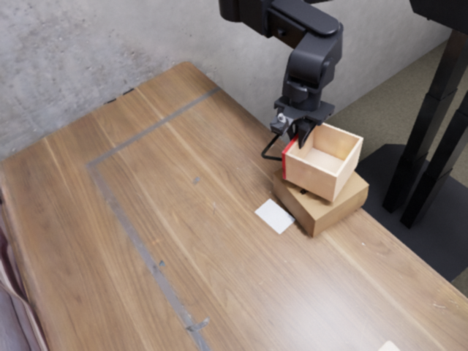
- Is the white card seen at [284, 219]'s width under 10 cm? (yes/no)
= Yes.
- From where this photo was taken, how far away is the white card seen at [284, 219]? (in cm) Roughly is fine.
= 83
- How long does the white card seen at [284, 219] measure from end to end? (in cm) Roughly is fine.
= 9
